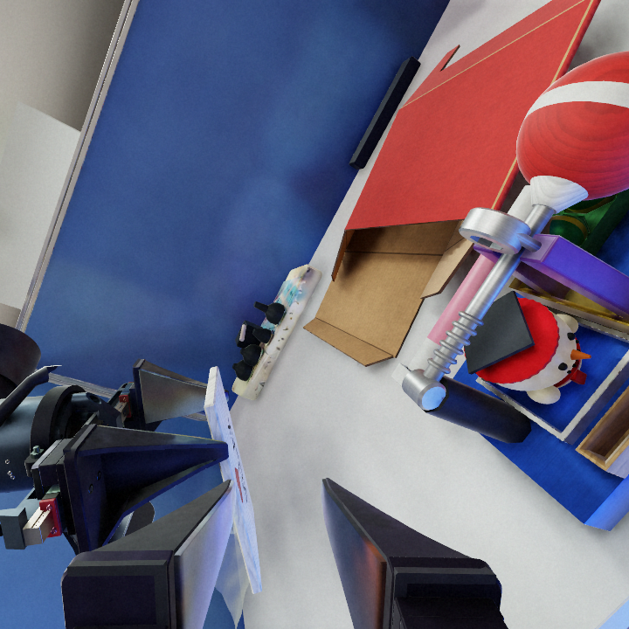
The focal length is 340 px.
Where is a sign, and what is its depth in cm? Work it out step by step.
Position in the image: (232, 471)
Edges: (208, 378), (262, 590)
Size in pixels = sqrt((262 - 208)^2 + (590 - 378)^2) = 219 px
True size: about 13.8 cm
Depth = focal length * true size / size in pixels = 340 * 13.8 / 219 = 21.4 cm
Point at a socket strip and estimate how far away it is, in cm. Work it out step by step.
Position in the image: (293, 301)
Edges: (240, 396), (310, 265)
Size in pixels = sqrt((310 - 240)^2 + (396 - 265)^2) = 149 px
True size: about 27.6 cm
Depth = focal length * true size / size in pixels = 340 * 27.6 / 149 = 63.0 cm
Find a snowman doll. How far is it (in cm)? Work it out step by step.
Position in the image: (550, 345)
Edges: (514, 389), (547, 308)
Size in pixels = sqrt((547 - 514)^2 + (389 - 308)^2) = 87 px
True size: about 4.7 cm
Depth = focal length * true size / size in pixels = 340 * 4.7 / 87 = 18.4 cm
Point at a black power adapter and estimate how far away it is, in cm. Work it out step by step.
Position in the image: (253, 335)
Edges: (235, 372), (258, 325)
Size in pixels = sqrt((258 - 235)^2 + (372 - 325)^2) = 52 px
True size: about 9.8 cm
Depth = focal length * true size / size in pixels = 340 * 9.8 / 52 = 64.1 cm
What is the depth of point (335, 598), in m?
0.317
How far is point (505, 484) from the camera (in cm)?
22.9
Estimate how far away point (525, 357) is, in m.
0.178
